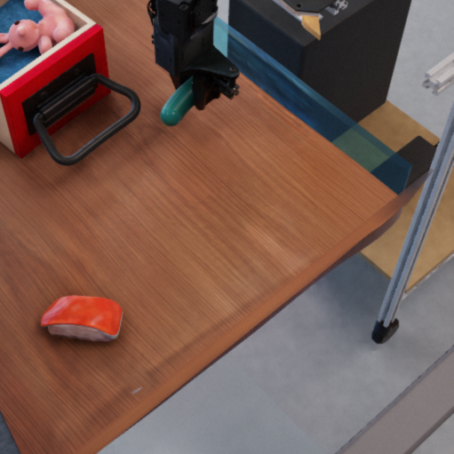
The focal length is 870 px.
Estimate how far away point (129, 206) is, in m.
0.78
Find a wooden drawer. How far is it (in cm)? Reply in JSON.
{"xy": [56, 83], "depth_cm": 78.3}
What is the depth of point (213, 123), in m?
0.83
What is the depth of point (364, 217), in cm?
76.6
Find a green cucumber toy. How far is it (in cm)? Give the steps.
Position in the image: (177, 113)
Endpoints: (171, 95), (190, 110)
Apparent span = sqrt((190 - 171)^2 + (110 - 95)^2) = 24 px
Physical span: about 2.1 cm
Depth = focal length * physical span / apparent span = 870 * 2.1 / 24 = 76.1 cm
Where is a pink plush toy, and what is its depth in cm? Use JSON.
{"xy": [18, 35], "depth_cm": 78.8}
